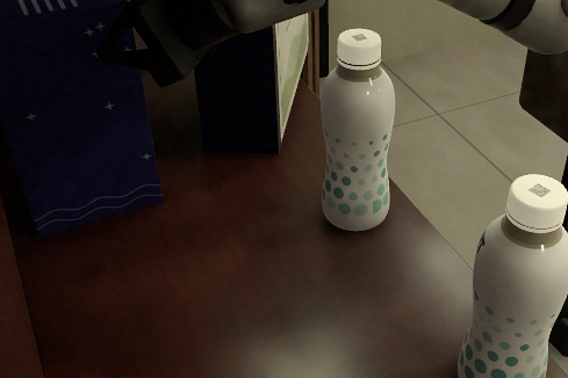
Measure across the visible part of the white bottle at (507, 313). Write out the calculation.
Physical span ≈ 6.0 cm
Edges: (472, 305), (554, 324)
Apparent span = sqrt((554 - 472)^2 + (324 - 305)^2) = 84 px
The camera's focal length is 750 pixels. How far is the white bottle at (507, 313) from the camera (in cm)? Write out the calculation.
Distance = focal length * physical span / apparent span = 750 * 6.0 / 84 = 53.6 cm
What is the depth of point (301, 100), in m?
0.971
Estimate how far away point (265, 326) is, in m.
0.669
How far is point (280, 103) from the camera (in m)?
0.842
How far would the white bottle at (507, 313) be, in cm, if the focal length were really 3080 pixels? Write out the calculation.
Distance = focal length * physical span / apparent span = 3080 * 6.0 / 84 = 220.0 cm
